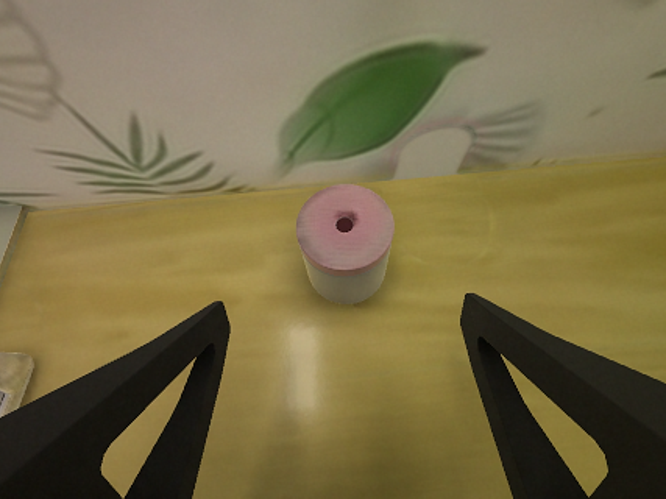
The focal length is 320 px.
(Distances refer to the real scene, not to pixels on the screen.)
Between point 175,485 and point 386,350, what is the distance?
0.398 feet

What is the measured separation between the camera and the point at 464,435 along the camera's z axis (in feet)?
0.54

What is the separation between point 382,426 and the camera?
6.58 inches

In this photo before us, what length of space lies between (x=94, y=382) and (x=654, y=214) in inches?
11.52

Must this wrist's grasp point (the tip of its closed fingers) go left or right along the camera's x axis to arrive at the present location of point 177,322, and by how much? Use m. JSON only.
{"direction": "left", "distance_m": 0.098}

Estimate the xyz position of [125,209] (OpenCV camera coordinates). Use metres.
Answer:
(-0.151, -0.029, 0.232)

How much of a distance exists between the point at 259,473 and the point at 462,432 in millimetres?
103

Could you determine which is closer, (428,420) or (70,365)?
(428,420)

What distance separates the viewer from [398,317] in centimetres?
19.0

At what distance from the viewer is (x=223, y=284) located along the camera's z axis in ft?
0.67

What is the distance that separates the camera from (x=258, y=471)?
16.1 centimetres

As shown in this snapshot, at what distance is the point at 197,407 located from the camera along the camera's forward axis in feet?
0.32

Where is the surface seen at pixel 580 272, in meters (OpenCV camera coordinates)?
(0.147, 0.014, 0.196)

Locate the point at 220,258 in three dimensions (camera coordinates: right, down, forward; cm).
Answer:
(-7.4, 0.6, 21.2)

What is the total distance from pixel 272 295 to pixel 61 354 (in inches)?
5.12

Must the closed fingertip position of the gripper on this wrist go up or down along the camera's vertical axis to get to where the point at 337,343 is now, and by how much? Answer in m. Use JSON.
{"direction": "down", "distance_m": 0.032}

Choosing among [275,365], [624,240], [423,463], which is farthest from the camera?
[624,240]

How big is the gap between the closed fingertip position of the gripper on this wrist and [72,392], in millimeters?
77

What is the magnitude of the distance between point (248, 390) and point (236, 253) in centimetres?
8.5

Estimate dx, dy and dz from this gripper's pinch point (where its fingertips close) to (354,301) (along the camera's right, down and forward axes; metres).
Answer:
(0.009, 0.009, 0.073)

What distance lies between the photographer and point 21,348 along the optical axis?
194 mm

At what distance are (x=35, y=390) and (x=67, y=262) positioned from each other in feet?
0.26

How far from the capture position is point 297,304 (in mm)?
196

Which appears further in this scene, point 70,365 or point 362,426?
point 70,365

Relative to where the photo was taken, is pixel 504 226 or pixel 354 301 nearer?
pixel 354 301

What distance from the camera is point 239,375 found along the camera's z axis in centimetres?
18.1

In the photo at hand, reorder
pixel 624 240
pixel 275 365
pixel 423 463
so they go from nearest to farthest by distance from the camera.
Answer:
pixel 423 463 < pixel 275 365 < pixel 624 240
